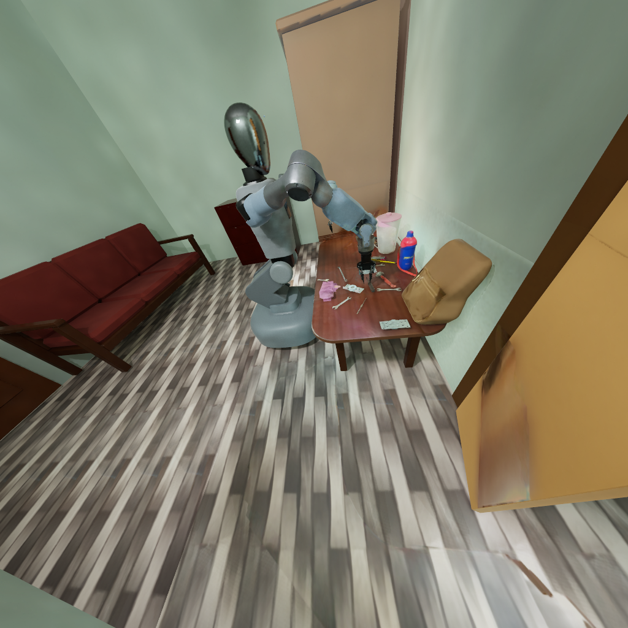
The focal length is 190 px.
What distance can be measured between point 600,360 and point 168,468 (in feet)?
5.407

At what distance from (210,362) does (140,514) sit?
2.814ft

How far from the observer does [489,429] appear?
2.049 feet

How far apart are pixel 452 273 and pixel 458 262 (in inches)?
1.67

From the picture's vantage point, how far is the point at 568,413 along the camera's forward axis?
36.7 centimetres

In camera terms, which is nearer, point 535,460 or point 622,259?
point 622,259

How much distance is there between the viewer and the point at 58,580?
784 mm

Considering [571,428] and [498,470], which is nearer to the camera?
[571,428]

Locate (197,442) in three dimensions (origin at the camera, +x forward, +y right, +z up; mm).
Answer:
(1083, -677, -748)

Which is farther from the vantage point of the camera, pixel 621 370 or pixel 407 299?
pixel 407 299

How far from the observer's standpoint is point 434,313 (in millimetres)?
724

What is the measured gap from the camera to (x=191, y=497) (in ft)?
2.949

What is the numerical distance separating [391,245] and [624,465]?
1215 mm

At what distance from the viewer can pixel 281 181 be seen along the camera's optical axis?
23.12 inches

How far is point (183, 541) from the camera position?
794 mm

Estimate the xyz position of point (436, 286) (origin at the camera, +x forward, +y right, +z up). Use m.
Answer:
(0.736, 0.485, 0.108)

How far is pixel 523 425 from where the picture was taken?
1.571 ft
